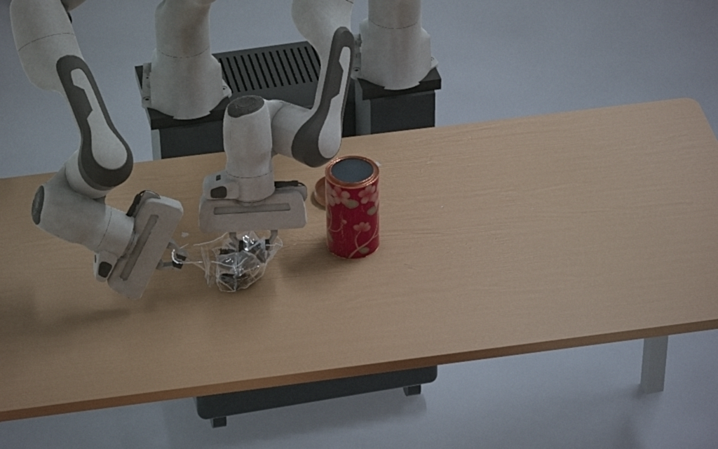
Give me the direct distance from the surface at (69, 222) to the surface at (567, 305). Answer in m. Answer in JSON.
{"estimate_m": 0.93}
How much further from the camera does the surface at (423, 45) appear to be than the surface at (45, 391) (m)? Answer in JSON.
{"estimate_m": 0.71}
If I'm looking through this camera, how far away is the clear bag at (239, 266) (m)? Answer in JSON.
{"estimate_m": 4.45}
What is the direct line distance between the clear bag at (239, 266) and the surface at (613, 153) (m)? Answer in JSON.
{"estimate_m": 0.86}
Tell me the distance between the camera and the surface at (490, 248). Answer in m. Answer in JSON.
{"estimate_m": 4.59}
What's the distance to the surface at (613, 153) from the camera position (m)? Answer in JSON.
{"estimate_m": 4.84}
